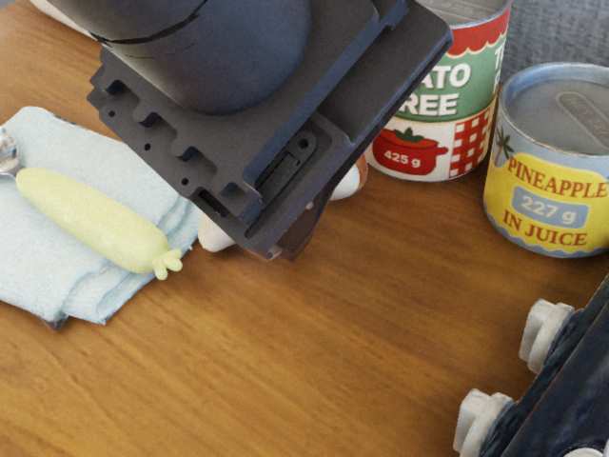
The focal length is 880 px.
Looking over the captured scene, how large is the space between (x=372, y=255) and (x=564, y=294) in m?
0.08

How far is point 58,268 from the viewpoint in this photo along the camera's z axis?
35.6 centimetres

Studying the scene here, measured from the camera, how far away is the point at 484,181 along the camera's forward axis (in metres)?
0.41

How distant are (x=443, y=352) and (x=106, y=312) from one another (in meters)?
0.13

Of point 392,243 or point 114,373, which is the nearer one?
point 114,373

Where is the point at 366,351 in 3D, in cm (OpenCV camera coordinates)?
(2.4, 4.7, 33.7)

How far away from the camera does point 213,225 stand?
36.4cm

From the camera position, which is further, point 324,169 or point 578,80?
point 578,80

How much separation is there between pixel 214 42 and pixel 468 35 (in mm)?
151

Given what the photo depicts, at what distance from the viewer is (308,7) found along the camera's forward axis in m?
0.28

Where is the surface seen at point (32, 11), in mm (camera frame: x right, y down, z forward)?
(-163, -130, 530)

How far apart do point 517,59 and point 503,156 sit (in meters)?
0.12

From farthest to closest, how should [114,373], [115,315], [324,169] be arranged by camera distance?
[115,315]
[114,373]
[324,169]

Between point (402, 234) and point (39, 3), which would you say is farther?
point (39, 3)

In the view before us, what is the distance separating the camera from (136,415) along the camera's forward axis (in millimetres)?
317

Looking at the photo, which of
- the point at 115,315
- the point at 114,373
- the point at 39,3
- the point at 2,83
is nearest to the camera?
the point at 114,373

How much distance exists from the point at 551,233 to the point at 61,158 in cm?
22.2

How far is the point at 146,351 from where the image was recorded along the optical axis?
338mm

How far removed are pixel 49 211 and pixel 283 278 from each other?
0.332 ft

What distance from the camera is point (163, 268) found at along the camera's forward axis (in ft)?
1.11

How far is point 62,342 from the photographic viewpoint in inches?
13.48

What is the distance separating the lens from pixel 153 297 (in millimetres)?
359

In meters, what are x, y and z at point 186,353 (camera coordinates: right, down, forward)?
(-0.045, 0.048, 0.338)
